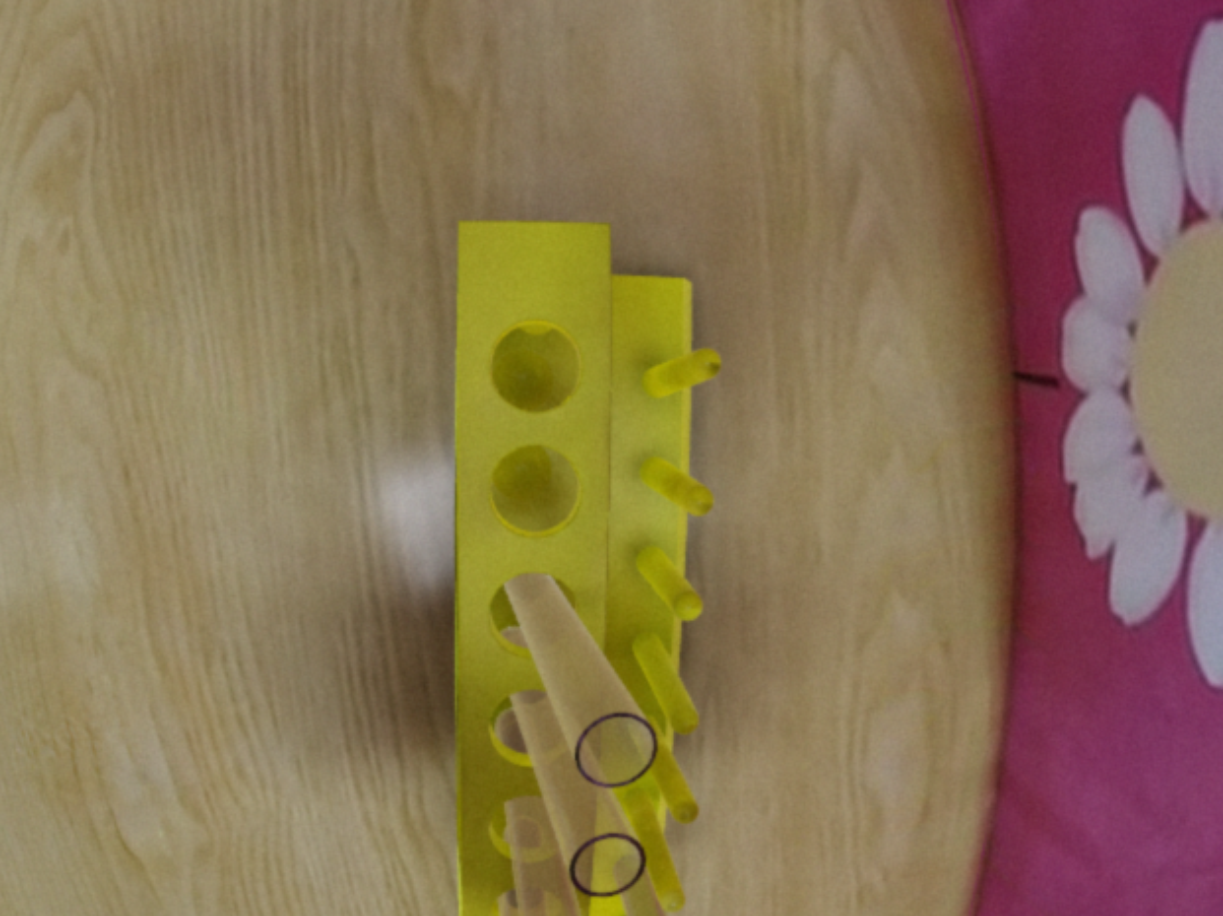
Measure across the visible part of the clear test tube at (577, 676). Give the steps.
Real size ≈ 1.4 cm
Opposite edges: (547, 692), (608, 661)
Apparent size = √((608 - 547)² + (692 - 661)²) = 68 px
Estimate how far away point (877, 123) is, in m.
0.257
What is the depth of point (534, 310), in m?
0.184
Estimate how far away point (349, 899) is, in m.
0.302
